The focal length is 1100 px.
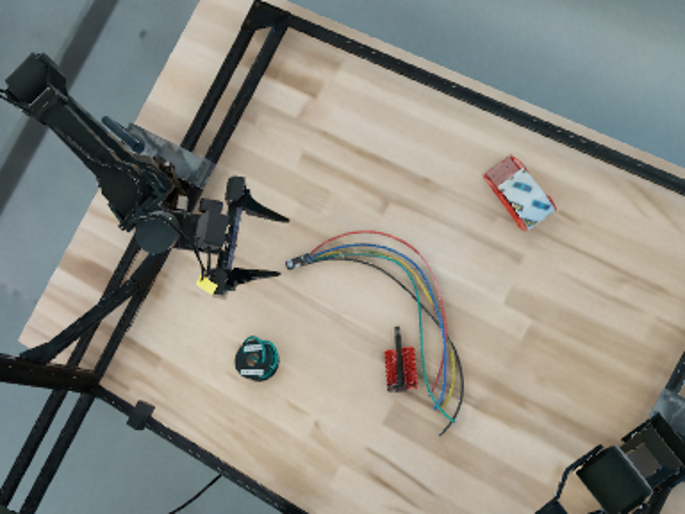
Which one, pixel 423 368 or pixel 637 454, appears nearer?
pixel 637 454

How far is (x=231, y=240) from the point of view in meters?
1.651

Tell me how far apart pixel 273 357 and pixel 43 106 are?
565 mm

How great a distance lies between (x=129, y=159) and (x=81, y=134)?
0.523 feet

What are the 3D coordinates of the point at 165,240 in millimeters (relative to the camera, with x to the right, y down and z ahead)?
(-252, -24, 1554)

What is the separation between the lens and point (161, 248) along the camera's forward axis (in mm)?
1555

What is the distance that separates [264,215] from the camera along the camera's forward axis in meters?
1.651

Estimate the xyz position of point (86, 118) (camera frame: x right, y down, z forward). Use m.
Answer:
(-0.405, -0.219, 1.726)

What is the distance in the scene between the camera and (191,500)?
2.651 meters

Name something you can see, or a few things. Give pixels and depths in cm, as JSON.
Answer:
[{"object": "tape roll", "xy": [514, 184], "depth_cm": 172.0}, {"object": "red block", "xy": [411, 361], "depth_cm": 178.2}]

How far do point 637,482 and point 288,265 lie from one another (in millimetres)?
779

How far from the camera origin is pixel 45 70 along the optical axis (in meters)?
1.663

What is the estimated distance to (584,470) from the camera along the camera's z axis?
1.306 m

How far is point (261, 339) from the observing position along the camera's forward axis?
1846 millimetres

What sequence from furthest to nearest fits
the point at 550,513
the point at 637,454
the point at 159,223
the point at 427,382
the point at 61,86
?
the point at 427,382 → the point at 61,86 → the point at 159,223 → the point at 637,454 → the point at 550,513

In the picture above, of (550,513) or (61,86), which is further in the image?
(61,86)

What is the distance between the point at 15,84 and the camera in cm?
166.3

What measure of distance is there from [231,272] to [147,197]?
0.552ft
